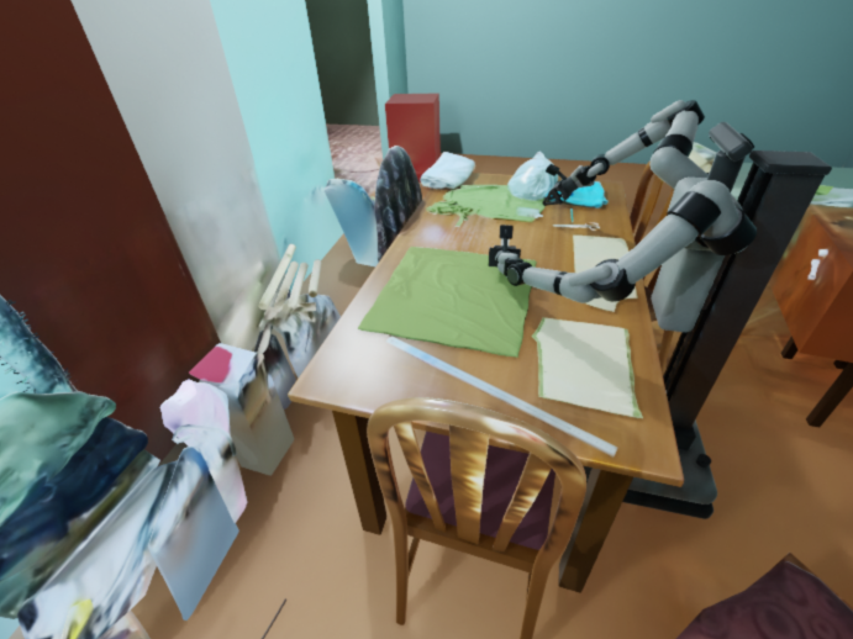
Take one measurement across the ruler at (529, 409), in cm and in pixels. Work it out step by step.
Actual size: about 62.7 cm
Edge pixels: (387, 339), (615, 452)
Size in pixels = sqrt((615 - 387)^2 + (452 - 339)^2) = 254 px
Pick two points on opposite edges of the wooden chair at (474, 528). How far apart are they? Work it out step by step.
Actual size: about 39.7 cm
Edge pixels: (384, 497), (559, 558)
Size in pixels = sqrt((559 - 384)^2 + (558 - 497)^2) = 185 px
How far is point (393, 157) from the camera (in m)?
1.76
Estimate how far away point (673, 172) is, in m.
1.19
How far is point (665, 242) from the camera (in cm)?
95.1
